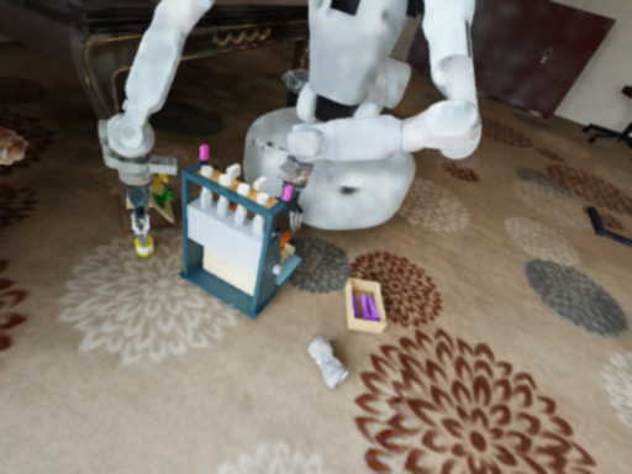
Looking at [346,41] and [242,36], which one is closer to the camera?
[346,41]

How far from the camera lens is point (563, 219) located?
1.782 m

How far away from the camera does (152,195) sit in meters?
1.024

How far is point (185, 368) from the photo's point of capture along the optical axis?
75.1 centimetres

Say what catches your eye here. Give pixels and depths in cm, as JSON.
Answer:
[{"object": "grey crushed can", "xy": [330, 367], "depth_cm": 78.0}, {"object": "open wooden box", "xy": [369, 288], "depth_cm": 104.3}]

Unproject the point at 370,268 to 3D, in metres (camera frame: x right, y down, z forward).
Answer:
(0.183, 0.105, 1.142)

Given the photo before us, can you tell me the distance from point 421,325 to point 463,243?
1.746 ft

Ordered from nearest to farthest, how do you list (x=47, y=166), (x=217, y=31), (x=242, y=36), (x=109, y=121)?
(x=109, y=121), (x=47, y=166), (x=217, y=31), (x=242, y=36)

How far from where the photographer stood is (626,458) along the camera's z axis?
829 mm

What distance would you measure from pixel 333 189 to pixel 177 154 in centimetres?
74.1

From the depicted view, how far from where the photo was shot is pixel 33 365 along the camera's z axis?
685 millimetres

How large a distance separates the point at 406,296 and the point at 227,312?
1.805 ft

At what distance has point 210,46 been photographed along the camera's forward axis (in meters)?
1.462

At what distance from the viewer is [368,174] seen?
1.086 m

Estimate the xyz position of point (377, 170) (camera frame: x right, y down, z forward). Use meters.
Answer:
(0.199, -0.215, 1.114)

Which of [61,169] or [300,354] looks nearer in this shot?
[300,354]

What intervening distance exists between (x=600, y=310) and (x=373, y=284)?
91.0 centimetres

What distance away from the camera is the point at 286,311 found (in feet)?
3.047
